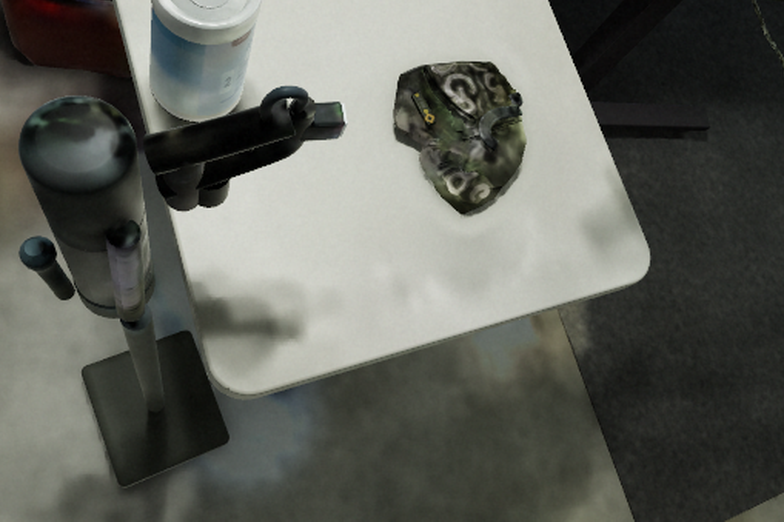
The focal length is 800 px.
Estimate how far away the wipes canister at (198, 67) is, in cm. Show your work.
Actual span ≈ 10.4 cm
Opposite edges: (149, 59), (244, 76)
Apparent span = √((244 − 149)² + (76 − 59)²) = 97 px
Depth = focal length × actual span ÷ apparent span = 800 × 10.4 ÷ 97 = 85.8 cm
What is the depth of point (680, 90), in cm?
240.8
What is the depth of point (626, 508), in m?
1.900
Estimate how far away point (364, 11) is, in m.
1.081
